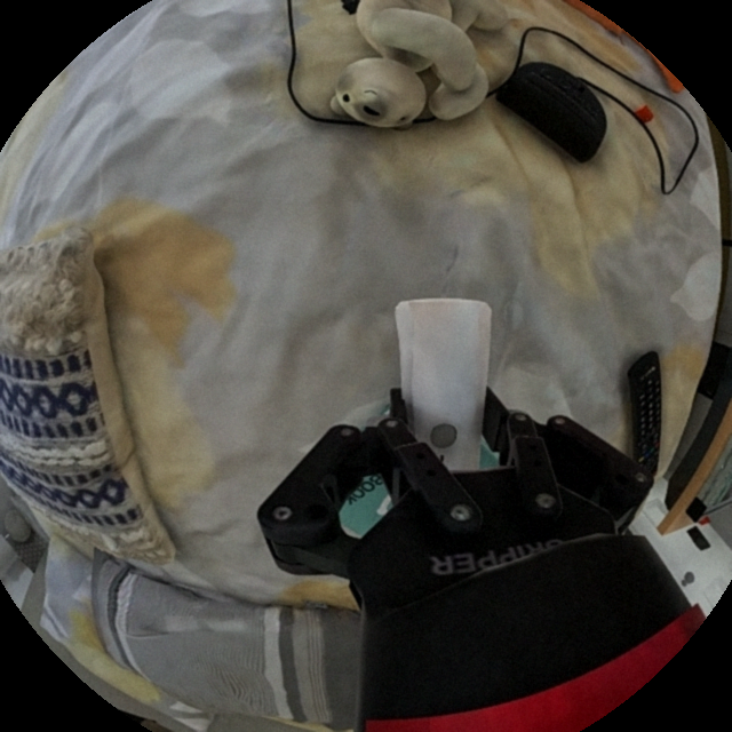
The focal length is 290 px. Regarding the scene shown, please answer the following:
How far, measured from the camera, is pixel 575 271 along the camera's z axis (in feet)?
0.617

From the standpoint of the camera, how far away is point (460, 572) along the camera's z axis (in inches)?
2.13

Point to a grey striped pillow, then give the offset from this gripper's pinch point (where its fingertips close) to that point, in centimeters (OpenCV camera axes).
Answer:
(281,642), offset (-18.0, 43.2, 14.6)

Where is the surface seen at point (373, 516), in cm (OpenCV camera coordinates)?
(0.7, 14.6, 25.9)

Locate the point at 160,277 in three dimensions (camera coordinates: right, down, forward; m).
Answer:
(-0.189, -0.082, 0.215)

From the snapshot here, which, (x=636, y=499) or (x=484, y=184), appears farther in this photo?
(x=484, y=184)

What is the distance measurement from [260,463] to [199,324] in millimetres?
149

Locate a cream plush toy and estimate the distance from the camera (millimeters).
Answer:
(366, 86), 119 millimeters

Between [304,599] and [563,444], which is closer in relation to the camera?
[563,444]

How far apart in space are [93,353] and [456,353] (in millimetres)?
308

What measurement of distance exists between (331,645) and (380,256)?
556 mm

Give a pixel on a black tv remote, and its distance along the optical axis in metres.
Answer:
[650, 431], 0.222 metres

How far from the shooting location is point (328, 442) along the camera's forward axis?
107mm

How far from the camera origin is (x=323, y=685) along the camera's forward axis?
0.910ft

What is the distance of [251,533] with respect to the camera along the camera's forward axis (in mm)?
308

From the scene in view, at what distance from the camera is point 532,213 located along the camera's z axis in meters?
0.182

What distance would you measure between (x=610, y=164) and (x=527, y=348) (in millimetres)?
201

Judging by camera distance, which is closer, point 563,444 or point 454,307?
point 563,444

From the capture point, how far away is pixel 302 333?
23.0 centimetres

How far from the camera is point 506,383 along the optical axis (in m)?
0.232
